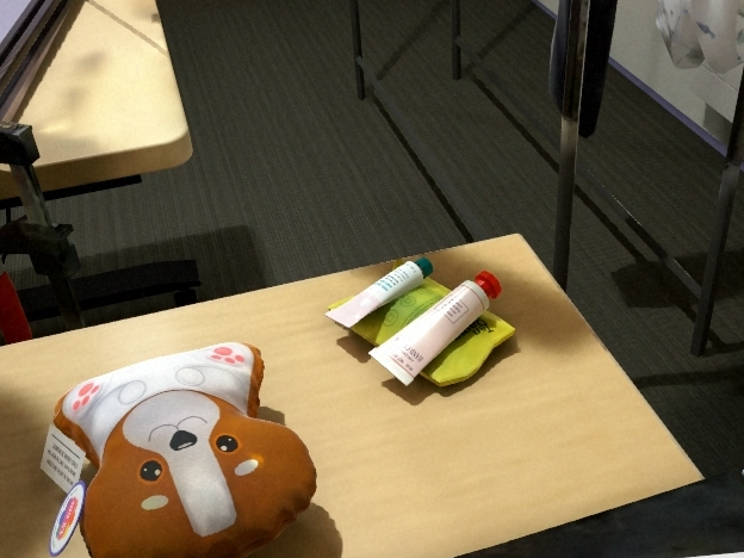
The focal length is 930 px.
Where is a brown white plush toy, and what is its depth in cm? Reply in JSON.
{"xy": [156, 452], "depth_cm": 38.9}
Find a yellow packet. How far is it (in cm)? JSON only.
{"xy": [454, 369], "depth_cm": 49.3}
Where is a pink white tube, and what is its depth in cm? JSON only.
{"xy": [363, 302], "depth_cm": 52.3}
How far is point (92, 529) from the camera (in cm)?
37.9
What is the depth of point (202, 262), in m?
1.964
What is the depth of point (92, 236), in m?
2.078
